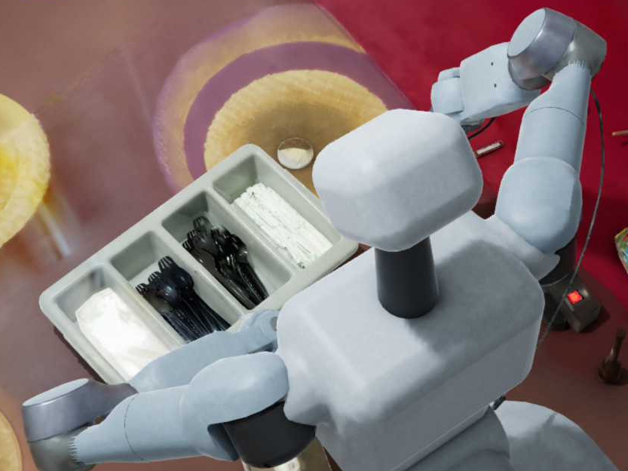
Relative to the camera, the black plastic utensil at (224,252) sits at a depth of 2.7m.
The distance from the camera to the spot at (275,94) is 2.9m.
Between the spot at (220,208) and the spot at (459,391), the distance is 1.0m.
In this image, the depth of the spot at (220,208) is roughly 2.7m.
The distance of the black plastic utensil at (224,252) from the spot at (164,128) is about 0.3m.
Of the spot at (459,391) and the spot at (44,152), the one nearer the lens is the spot at (459,391).
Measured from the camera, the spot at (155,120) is 2.9m away.
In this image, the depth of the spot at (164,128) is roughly 2.9m.
